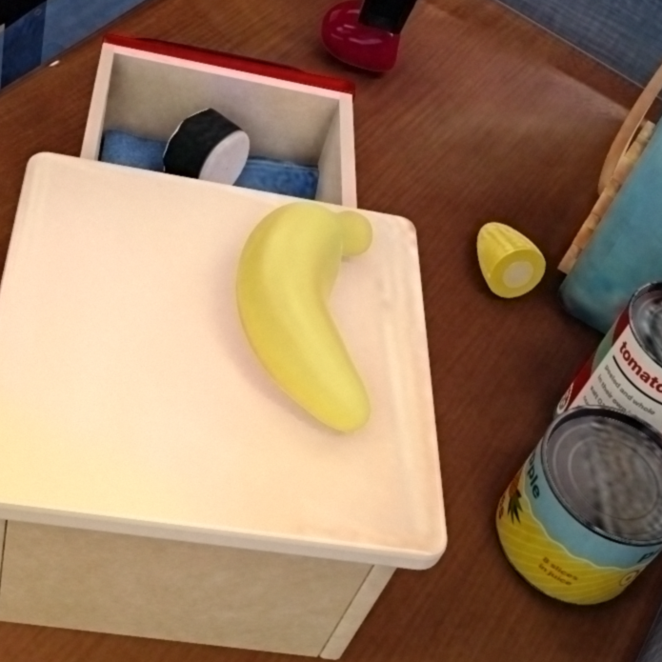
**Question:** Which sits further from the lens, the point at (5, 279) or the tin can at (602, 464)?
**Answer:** I'd go with the tin can at (602, 464).

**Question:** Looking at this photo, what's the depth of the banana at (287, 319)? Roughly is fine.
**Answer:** 15 in from the camera.

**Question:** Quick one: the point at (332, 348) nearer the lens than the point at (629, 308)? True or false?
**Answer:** true

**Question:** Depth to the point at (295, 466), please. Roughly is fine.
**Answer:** About 15 in.

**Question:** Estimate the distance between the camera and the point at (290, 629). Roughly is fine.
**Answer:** 17 in, roughly.

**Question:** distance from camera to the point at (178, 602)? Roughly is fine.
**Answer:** 16 in, roughly.

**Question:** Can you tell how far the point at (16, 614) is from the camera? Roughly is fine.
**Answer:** 16 in from the camera.

